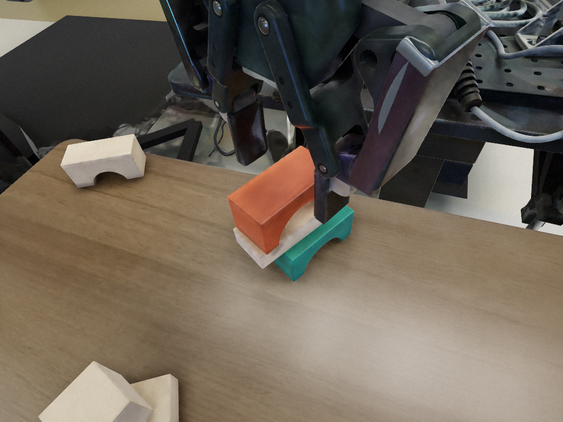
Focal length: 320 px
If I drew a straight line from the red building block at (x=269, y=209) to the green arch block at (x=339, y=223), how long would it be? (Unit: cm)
Approximately 6.7 cm
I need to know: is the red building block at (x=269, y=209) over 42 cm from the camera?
No
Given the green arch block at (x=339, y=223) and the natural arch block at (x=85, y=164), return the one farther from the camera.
The natural arch block
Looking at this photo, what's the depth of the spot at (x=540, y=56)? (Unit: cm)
Approximately 32.1 cm
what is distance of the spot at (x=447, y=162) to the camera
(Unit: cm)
Approximately 99.5 cm
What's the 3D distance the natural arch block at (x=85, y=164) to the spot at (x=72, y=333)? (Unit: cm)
Approximately 14.4 cm
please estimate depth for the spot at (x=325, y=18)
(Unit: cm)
Approximately 9.4 cm
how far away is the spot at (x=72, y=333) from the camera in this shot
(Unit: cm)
Approximately 21.5 cm
